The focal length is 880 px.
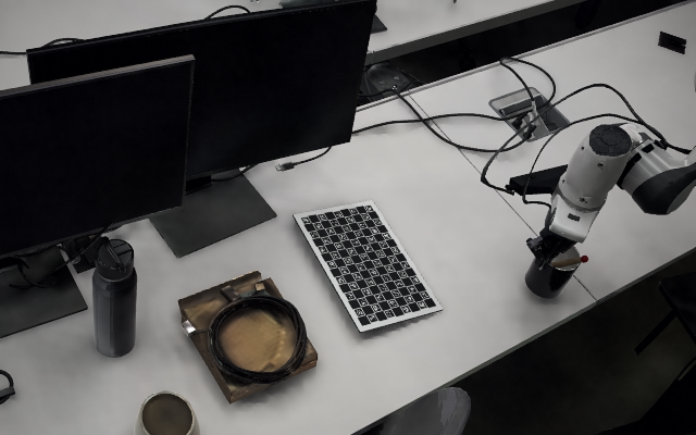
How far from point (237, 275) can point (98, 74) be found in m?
0.553

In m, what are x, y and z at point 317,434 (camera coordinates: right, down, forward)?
(-0.053, 0.373, 1.508)

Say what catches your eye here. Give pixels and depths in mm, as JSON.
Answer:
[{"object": "black mug", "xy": [544, 284], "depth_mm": 1740}, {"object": "desk outlet", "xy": [523, 104], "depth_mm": 2210}, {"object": "black flask", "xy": [116, 308], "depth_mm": 1404}, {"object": "coiled black cable", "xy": [248, 300], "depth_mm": 1583}]

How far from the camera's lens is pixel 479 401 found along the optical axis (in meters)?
2.477

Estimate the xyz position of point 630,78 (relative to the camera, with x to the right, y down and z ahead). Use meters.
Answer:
(0.758, -0.372, 2.356)

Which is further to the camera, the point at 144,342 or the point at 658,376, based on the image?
the point at 658,376

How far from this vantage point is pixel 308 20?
59.63 inches

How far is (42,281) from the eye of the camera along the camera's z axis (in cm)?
159.2

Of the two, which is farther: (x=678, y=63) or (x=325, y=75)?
(x=678, y=63)

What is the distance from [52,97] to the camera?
1.246m

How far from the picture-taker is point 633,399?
2.582 m

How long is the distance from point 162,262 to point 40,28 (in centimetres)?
73.4

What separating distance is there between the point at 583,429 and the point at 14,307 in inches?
64.03

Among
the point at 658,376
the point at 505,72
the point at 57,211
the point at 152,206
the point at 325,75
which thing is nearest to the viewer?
the point at 57,211

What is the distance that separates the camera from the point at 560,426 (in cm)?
247.4

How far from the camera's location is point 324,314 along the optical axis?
5.485 feet

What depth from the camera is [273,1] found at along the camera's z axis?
227.8cm

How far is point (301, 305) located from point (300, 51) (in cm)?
47.7
